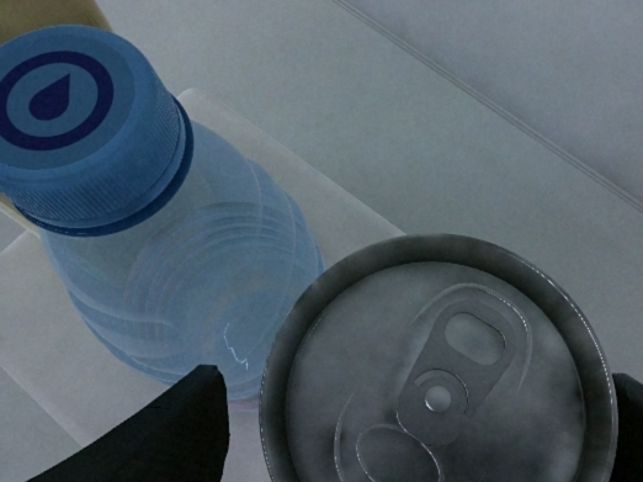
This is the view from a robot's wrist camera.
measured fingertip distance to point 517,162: 35.0 cm.
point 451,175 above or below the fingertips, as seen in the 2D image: Above.
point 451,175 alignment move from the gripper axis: 3.7 cm to the right and 2.6 cm down.
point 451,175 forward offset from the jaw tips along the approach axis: 32.7 cm.
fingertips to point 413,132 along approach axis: 35.3 cm.
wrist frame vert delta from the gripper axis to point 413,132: 0.3 cm up.
